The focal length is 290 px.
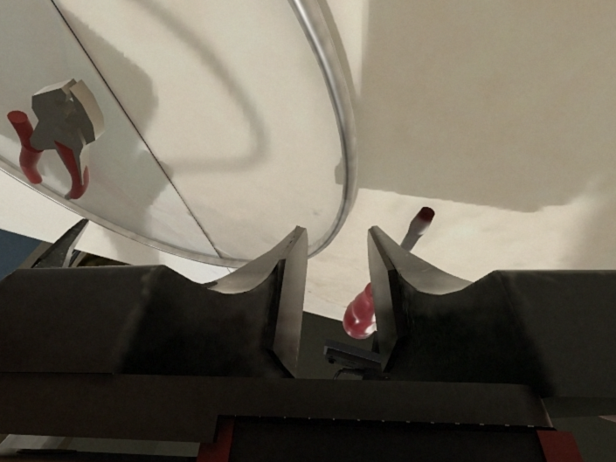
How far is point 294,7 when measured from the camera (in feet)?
0.308

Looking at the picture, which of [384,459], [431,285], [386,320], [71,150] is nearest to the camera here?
[384,459]

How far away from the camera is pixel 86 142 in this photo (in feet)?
0.625

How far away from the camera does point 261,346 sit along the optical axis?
77mm

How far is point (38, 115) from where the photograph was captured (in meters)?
0.177

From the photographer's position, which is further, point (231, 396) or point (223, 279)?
point (223, 279)

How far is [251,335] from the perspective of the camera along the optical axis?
69 millimetres

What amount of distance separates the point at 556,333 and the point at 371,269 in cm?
10.5

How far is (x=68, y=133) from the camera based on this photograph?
181 millimetres

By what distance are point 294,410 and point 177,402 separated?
0.011 meters

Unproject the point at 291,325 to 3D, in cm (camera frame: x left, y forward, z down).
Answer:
(0.6, 10.6, 3.5)

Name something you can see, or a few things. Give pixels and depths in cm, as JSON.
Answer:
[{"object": "red handled slip joint pliers", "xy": [79, 125], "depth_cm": 17.7}]

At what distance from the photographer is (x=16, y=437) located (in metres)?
0.362

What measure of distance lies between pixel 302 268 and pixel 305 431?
107 mm

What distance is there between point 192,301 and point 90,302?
1.2 centimetres

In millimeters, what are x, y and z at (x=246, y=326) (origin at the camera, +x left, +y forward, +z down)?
(14, 66, 22)

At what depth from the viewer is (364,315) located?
0.262 m

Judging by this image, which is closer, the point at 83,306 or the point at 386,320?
the point at 83,306
